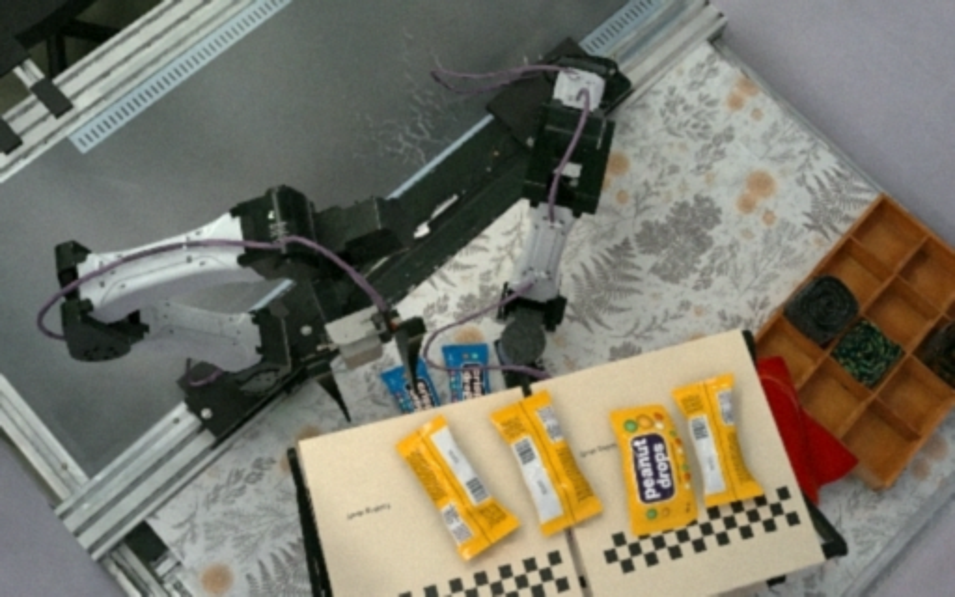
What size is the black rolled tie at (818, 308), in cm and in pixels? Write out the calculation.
Physical span ~ 9.2 cm
Edge pixels: (798, 330), (844, 283)
Span in the image = sqrt((844 - 798)**2 + (330 - 283)**2) = 66 px
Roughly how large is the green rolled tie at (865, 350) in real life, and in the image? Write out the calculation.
Physical span ~ 7.7 cm
Edge pixels: (847, 333), (887, 370)
Span in the image = sqrt((887 - 847)**2 + (370 - 333)**2) = 54 px
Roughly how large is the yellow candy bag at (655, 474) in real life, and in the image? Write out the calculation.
Physical span ~ 12.3 cm
Edge pixels: (643, 407), (666, 529)
Span in the image = sqrt((666 - 643)**2 + (529 - 407)**2) = 124 px
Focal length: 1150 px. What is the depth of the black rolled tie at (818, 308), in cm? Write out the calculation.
Distance from the camera = focal length * physical span / span in the image = 1150 * 9.2 / 66 = 160.3 cm
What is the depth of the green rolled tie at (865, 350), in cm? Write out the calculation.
Distance from the camera = focal length * physical span / span in the image = 1150 * 7.7 / 54 = 164.0 cm
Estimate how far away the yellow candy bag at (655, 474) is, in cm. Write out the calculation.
Distance from the camera = focal length * physical span / span in the image = 1150 * 12.3 / 124 = 114.1 cm
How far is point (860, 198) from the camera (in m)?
1.755
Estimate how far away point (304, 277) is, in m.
1.178
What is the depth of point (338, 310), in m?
1.206
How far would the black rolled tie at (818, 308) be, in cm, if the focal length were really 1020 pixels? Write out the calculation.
Distance from the camera = focal length * physical span / span in the image = 1020 * 9.2 / 66 = 142.2 cm
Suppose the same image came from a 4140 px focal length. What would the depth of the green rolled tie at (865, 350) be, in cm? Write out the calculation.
Distance from the camera = focal length * physical span / span in the image = 4140 * 7.7 / 54 = 590.3 cm
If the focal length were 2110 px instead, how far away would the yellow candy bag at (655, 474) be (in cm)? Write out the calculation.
Distance from the camera = focal length * physical span / span in the image = 2110 * 12.3 / 124 = 209.3 cm
